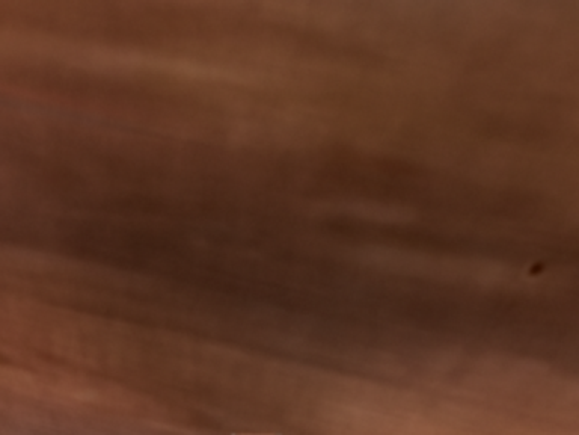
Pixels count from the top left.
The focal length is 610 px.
What depth does the camera see the surface at (300, 104) at? No need to be exact. The surface at (300, 104) lies at roughly 0.13 m from the camera.
Is the surface at (299, 426) more in the foreground than the surface at (287, 160)? Reply YES or NO. NO.
Is the surface at (418, 61) less than 0.3 m out from the lens? Reply YES or NO. YES.
which is nearer, the surface at (291, 346) or the surface at (62, 85) Between the surface at (291, 346) and the surface at (62, 85), the lens is nearest to the surface at (62, 85).
Would the surface at (252, 243) be more than 0.07 m from the camera in this shot? Reply YES or NO. YES.
